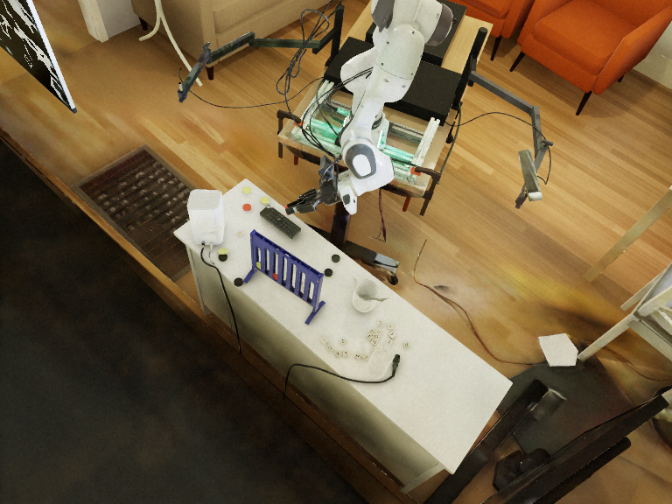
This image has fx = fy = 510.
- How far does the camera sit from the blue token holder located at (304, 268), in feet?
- 4.9ft
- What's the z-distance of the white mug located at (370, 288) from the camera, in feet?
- 5.6ft
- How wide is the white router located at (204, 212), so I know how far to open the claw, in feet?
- 0.4ft
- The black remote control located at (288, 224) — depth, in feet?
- 6.1ft
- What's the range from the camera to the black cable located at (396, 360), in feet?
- 5.3ft
